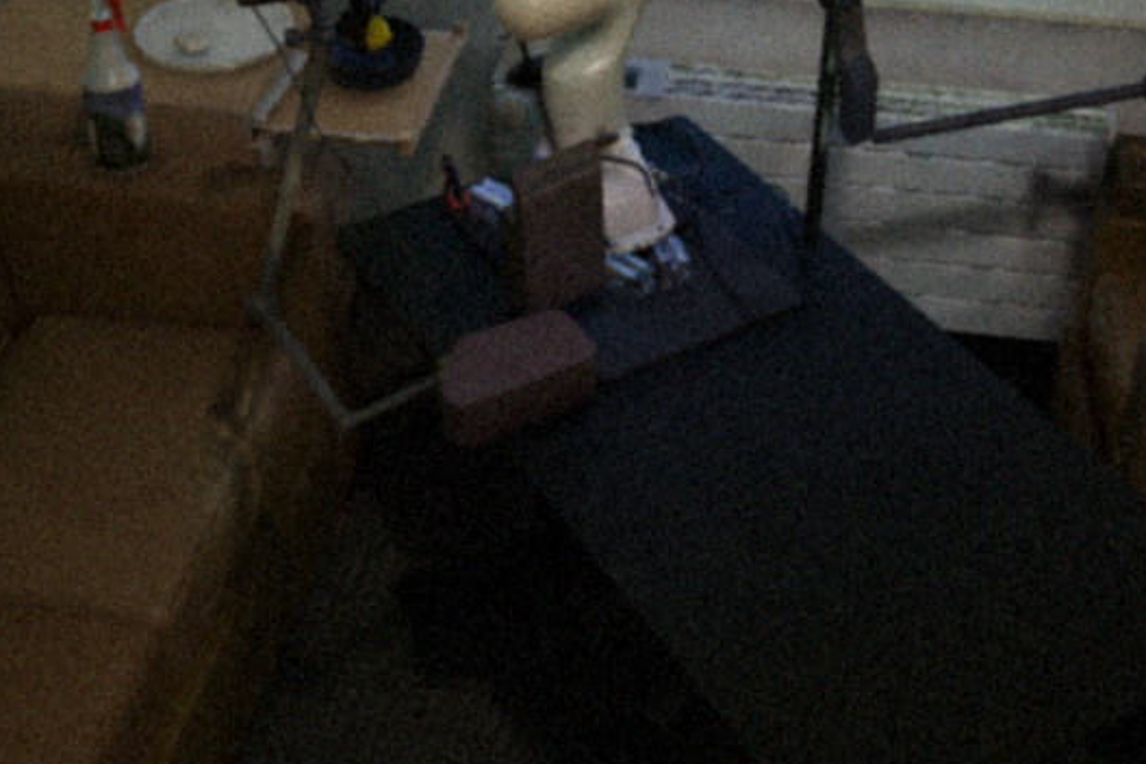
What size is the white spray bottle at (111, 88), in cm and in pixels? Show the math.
Real span ≈ 22.6 cm
Edge pixels: (102, 32), (125, 173)
Span in pixels = √((125 − 102)² + (173 − 32)²) = 143 px
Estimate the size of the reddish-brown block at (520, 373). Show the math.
Real span ≈ 20.8 cm
Edge pixels: (442, 402), (596, 345)
Span in pixels = √((596 − 442)² + (402 − 345)²) = 164 px
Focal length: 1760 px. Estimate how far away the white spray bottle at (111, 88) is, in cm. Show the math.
Distance from the camera = focal length × real span ÷ span in pixels = 1760 × 22.6 ÷ 143 = 278.2 cm
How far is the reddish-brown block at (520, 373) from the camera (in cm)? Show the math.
Distance from the camera = focal length × real span ÷ span in pixels = 1760 × 20.8 ÷ 164 = 223.2 cm
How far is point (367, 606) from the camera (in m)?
2.917
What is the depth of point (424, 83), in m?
2.935
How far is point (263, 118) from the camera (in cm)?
284.5
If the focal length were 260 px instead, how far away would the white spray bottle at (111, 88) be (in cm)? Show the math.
Distance from the camera = focal length × real span ÷ span in pixels = 260 × 22.6 ÷ 143 = 41.1 cm
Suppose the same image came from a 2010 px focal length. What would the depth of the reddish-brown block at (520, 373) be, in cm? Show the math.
Distance from the camera = focal length × real span ÷ span in pixels = 2010 × 20.8 ÷ 164 = 254.9 cm
